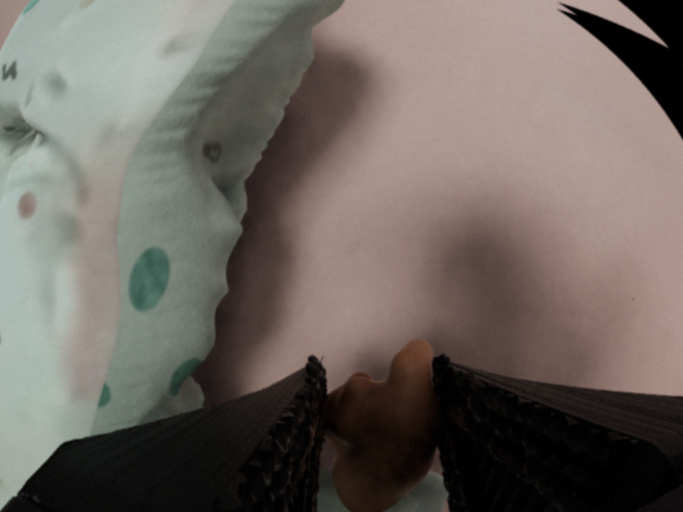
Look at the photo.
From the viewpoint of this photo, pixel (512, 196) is 13.8 cm away.
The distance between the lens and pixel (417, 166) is 14.1 cm.
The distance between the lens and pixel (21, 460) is 6.3 cm.
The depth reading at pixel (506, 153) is 13.8 cm.
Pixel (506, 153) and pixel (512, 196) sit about 2.0 cm from each other.
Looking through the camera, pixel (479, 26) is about 13.9 cm away.
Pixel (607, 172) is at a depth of 13.6 cm.
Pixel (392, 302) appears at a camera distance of 14.2 cm.
